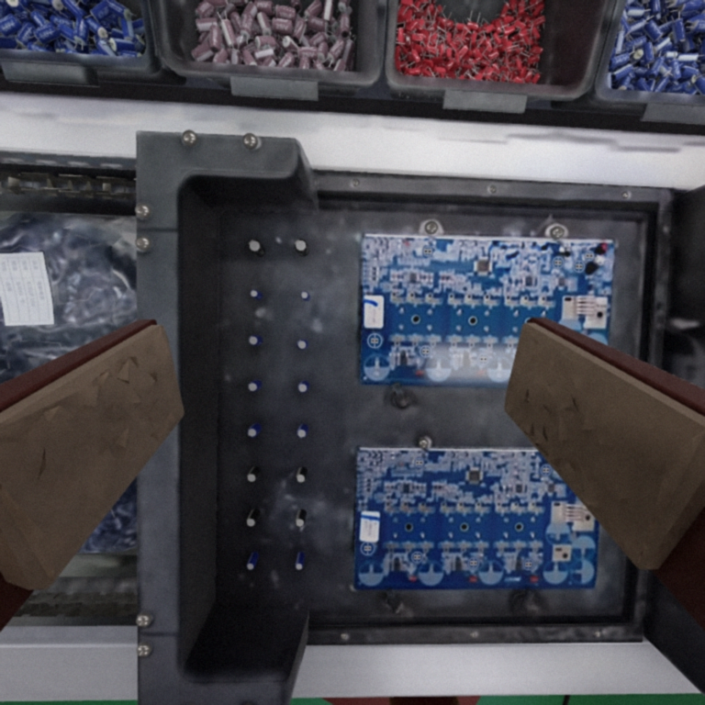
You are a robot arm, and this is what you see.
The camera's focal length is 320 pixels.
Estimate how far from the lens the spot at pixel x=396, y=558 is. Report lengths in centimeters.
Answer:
21.2
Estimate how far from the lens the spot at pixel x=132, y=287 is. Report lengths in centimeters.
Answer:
28.8
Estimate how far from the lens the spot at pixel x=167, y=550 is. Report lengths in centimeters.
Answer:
16.0
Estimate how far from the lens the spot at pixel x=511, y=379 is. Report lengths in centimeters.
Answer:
7.4
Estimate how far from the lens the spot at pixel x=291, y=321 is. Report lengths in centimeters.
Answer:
20.4
